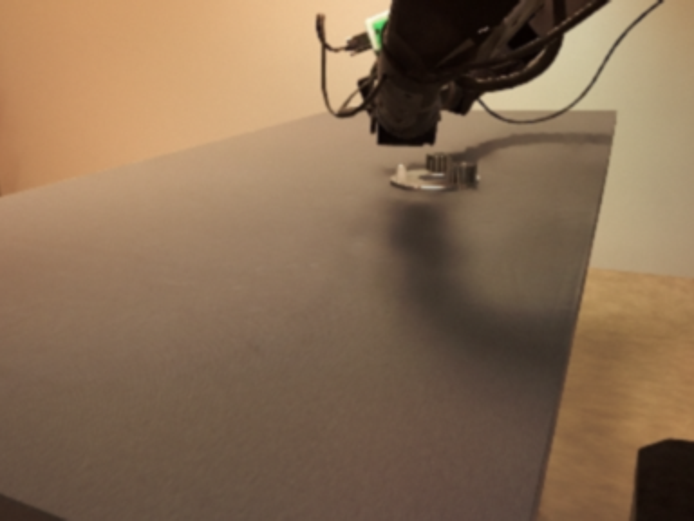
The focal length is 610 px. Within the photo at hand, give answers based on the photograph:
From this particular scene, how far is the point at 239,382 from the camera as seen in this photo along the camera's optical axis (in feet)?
1.33

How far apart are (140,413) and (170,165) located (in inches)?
34.99

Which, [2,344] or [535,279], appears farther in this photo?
[535,279]

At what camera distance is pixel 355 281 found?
57.3 cm

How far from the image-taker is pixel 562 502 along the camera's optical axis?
1541mm

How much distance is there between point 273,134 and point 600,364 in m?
1.43

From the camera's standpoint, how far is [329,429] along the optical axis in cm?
35.3

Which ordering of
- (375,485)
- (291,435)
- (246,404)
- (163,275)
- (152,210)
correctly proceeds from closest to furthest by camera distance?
(375,485)
(291,435)
(246,404)
(163,275)
(152,210)

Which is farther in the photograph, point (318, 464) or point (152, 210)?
point (152, 210)

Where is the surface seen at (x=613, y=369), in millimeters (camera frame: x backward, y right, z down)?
(-2136, 927, 381)

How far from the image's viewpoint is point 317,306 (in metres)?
0.52

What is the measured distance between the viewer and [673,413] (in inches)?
74.14

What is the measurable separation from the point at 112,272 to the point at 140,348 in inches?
7.48

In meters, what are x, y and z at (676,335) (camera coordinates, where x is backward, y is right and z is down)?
(-2.361, 1.266, 0.288)

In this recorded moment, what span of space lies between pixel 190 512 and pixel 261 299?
0.857ft

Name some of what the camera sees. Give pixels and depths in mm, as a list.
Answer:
- silver carrier plate (416, 179): 942 mm

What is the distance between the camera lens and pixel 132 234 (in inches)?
29.44

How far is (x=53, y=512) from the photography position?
0.30 m
